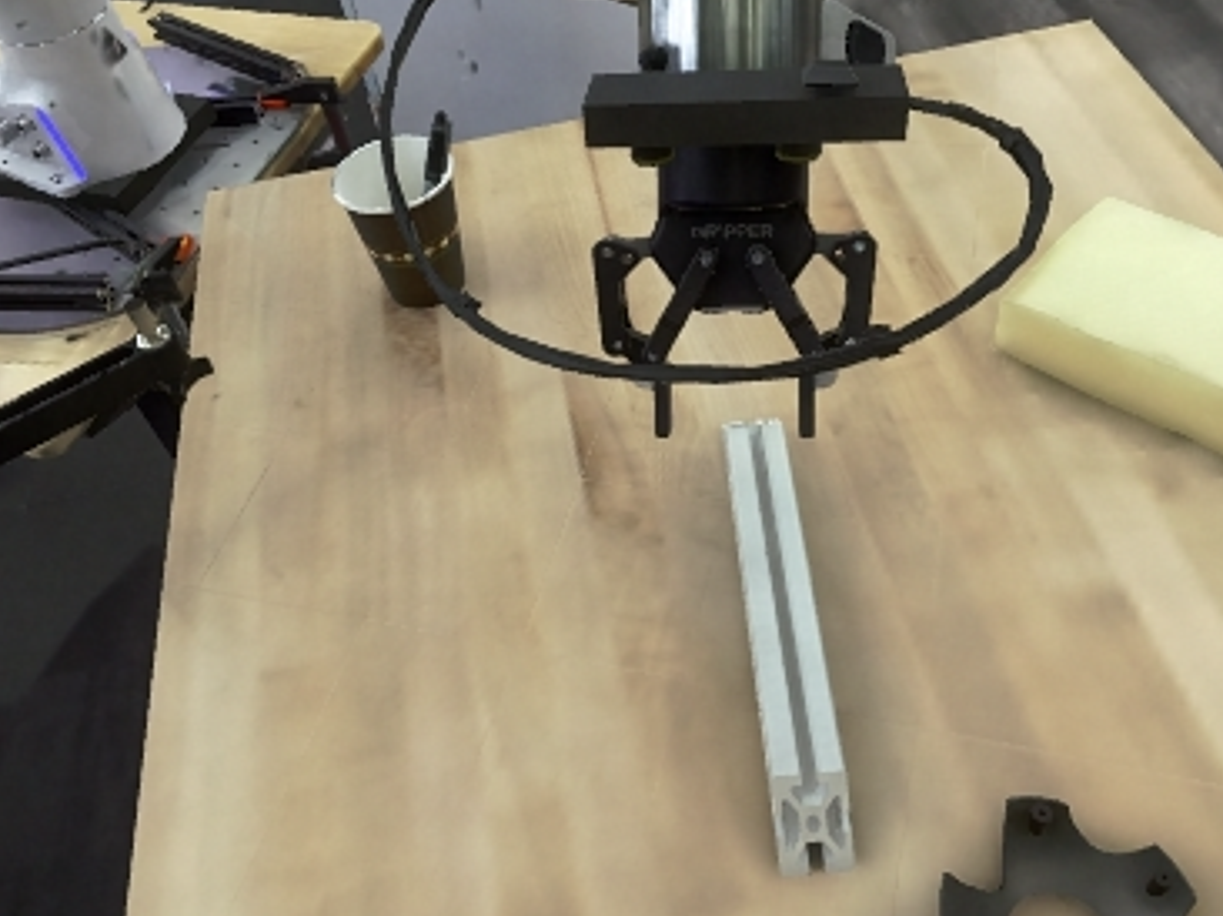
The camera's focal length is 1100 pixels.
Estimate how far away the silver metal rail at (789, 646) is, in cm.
59.7
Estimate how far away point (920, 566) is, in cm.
66.1
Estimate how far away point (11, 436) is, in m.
0.629
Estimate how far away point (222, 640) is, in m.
0.681
